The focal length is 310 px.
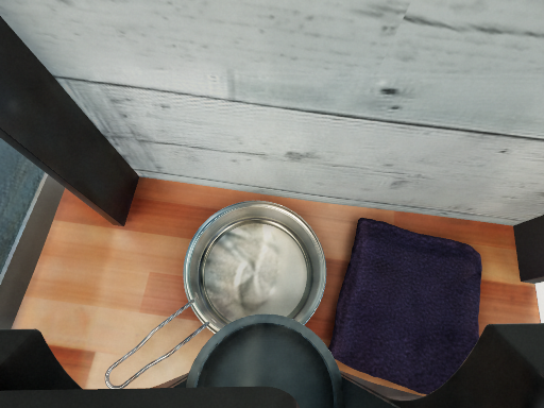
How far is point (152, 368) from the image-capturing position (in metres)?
0.22

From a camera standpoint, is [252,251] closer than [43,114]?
No

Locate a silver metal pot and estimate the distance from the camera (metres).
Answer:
(270, 266), 0.245 metres

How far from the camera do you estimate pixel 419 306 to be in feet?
0.76

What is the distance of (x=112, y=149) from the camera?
0.719ft

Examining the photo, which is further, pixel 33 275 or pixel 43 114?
pixel 33 275

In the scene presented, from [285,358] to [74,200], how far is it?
220 millimetres

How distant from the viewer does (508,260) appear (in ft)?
0.83

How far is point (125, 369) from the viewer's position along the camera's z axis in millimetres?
219

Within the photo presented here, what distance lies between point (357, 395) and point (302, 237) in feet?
0.47

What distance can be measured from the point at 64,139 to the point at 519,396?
207 mm

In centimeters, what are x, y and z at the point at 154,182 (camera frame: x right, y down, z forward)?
(-10.0, -1.9, 26.7)

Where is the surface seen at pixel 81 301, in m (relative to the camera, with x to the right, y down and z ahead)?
(-0.142, 0.072, 0.233)

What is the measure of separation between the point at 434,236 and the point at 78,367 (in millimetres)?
281

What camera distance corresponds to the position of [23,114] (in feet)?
0.48

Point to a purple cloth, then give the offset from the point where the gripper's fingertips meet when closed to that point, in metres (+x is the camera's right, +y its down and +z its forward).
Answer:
(406, 335), offset (0.101, 0.012, 0.077)

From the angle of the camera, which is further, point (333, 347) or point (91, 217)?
point (91, 217)

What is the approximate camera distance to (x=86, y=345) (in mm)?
223

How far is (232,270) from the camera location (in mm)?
243
